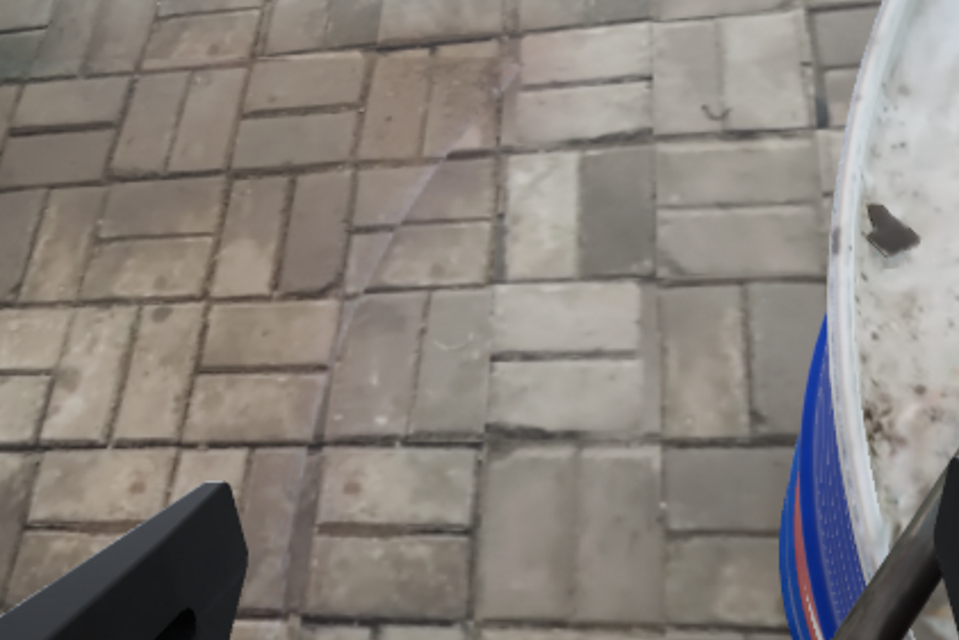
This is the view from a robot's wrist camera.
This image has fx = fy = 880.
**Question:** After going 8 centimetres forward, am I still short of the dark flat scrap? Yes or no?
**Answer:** yes

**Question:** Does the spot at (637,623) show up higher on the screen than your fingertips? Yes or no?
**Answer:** No.

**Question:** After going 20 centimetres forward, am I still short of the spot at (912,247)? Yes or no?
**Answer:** no

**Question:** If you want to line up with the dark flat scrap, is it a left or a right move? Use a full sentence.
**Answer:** Measured against the claw, the dark flat scrap lies right.

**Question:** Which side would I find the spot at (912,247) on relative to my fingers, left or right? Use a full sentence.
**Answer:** For alignment with the spot at (912,247), the direction of travel is right.

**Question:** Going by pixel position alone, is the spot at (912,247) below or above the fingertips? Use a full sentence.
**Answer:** In the photo, the spot at (912,247) is above the fingertips.

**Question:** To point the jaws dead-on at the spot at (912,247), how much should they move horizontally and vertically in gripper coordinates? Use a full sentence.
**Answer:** Aligning the claw with the spot at (912,247) in the end effector's frame takes 9.3 centimetres to the right and 3.8 centimetres down.

